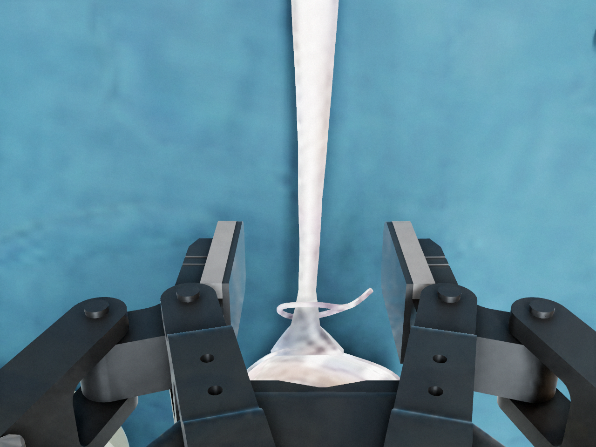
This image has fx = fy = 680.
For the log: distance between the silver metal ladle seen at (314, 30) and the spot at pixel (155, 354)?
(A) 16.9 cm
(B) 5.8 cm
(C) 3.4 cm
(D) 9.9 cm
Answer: (D) 9.9 cm
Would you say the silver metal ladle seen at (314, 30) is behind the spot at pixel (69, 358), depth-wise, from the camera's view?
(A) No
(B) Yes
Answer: (B) Yes
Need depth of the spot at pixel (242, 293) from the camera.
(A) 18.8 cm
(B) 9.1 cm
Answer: (A) 18.8 cm
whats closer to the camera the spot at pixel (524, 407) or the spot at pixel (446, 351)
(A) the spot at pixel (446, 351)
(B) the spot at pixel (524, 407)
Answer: (A) the spot at pixel (446, 351)
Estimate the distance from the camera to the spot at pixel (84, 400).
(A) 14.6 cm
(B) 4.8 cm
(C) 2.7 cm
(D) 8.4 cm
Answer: (A) 14.6 cm
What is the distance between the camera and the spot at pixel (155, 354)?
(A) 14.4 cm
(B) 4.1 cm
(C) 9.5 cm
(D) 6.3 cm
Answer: (A) 14.4 cm
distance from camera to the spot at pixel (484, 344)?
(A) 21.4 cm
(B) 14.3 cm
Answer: (B) 14.3 cm
